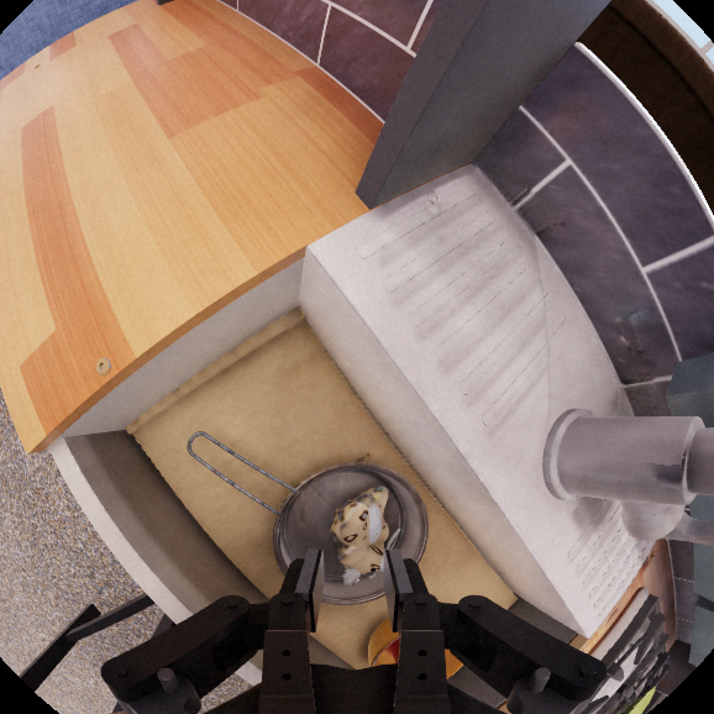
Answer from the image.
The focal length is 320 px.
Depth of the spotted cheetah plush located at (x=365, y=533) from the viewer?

Its depth is about 17.0 cm.

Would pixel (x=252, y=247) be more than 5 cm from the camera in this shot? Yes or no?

yes

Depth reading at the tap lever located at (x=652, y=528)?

It's 8.9 cm away.

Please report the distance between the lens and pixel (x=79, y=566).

Depth: 45.1 cm.

